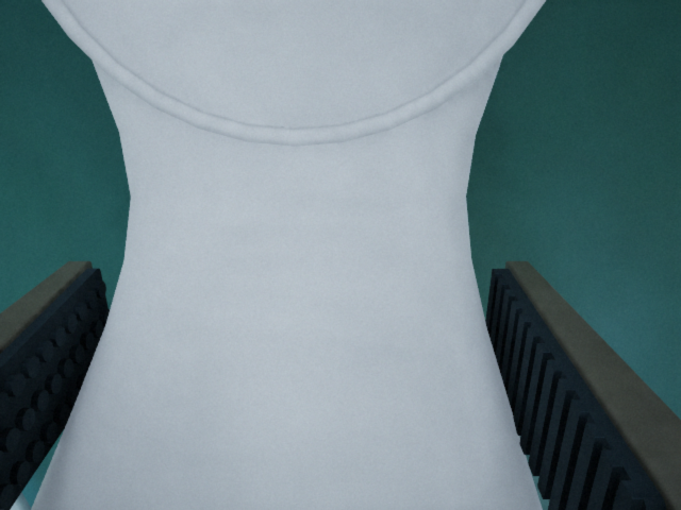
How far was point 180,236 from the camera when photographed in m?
0.091

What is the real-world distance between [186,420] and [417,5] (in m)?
0.074

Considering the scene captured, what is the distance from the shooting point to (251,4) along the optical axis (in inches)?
3.36

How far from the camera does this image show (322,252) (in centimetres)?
9.0

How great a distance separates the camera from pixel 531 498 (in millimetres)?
79

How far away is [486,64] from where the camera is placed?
0.086 metres

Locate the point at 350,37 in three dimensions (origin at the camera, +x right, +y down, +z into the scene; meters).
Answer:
(0.002, -0.035, 0.086)

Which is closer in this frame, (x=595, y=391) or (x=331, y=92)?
(x=595, y=391)

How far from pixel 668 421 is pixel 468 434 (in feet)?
0.091

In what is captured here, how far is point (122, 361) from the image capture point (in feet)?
0.279

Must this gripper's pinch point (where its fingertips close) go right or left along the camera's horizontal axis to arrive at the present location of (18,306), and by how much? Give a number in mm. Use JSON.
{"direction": "left", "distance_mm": 43}

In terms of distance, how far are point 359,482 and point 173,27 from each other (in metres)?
0.076

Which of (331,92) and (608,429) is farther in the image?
(331,92)

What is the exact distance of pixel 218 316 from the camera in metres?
0.087

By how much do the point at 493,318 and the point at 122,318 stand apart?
65mm

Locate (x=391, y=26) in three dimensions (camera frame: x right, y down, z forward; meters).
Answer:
(0.008, -0.037, 0.086)

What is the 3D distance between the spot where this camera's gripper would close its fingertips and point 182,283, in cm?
3.1

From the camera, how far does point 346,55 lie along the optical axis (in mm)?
87

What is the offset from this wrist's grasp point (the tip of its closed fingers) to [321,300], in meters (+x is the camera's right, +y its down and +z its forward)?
(0.005, 0.001, -0.026)

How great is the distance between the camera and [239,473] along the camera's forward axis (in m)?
0.076

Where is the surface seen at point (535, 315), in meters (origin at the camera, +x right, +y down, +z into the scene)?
(0.031, 0.009, 0.084)

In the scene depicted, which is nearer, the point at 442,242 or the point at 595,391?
the point at 595,391

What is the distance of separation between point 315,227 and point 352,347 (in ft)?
0.069

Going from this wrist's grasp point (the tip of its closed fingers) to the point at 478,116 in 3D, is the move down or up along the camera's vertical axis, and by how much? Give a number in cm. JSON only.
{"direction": "up", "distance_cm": 3.0}
